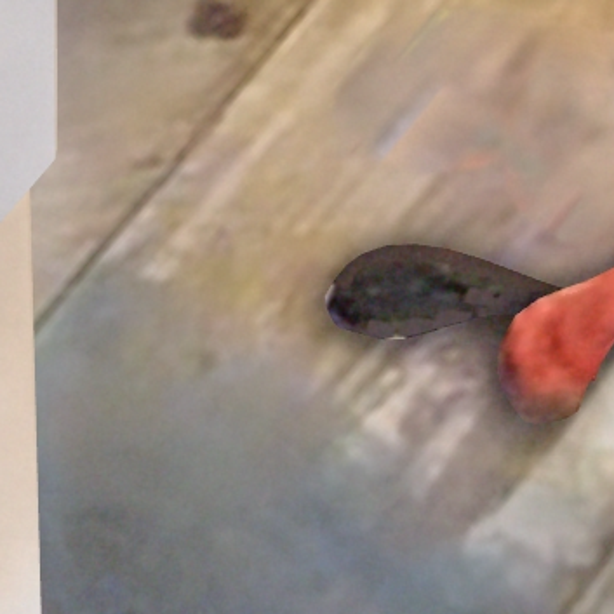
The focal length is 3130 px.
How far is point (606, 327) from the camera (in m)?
0.920
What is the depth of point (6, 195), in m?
0.168
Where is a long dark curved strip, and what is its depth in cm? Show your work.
Location: (451, 294)
Edge pixels: (325, 297), (540, 281)
Size in the image = √((540 − 325)² + (297 − 281)²) = 216 px
Real size ≈ 6.5 cm
Distance = focal length × real size ÷ size in the image = 3130 × 6.5 ÷ 216 = 94.2 cm
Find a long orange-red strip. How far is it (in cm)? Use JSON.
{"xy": [571, 355], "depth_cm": 91.3}
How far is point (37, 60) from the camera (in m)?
0.153
